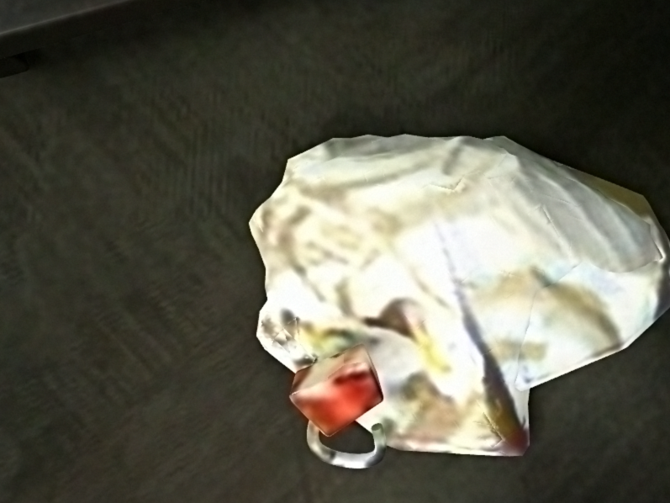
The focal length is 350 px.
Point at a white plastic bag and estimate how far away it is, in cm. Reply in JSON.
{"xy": [424, 303], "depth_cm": 33.9}
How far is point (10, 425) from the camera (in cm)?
36.2
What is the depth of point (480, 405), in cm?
34.7
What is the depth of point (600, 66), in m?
0.429
